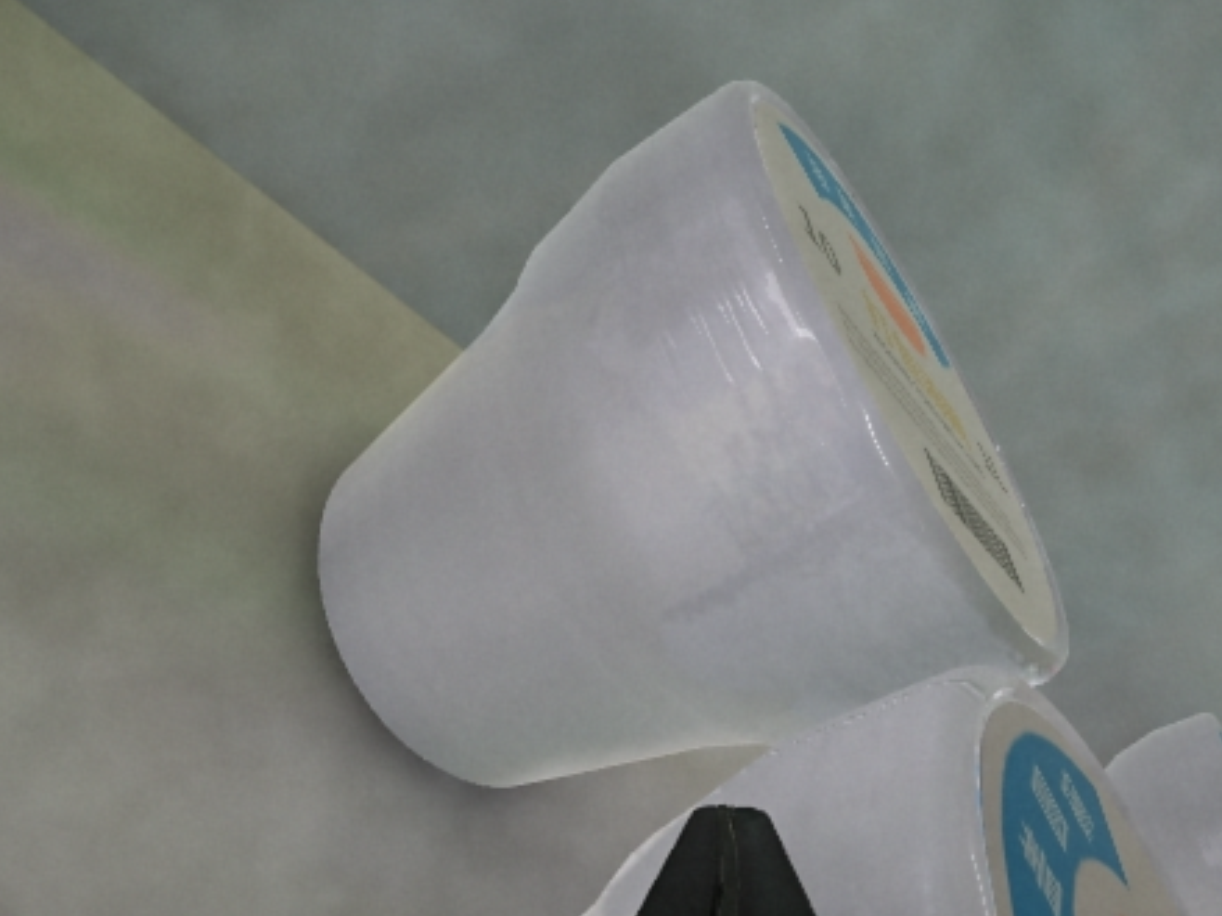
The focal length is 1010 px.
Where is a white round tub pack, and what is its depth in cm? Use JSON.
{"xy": [727, 513], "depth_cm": 16.5}
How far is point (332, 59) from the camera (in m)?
0.272
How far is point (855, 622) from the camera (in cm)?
17.0
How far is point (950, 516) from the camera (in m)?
0.174
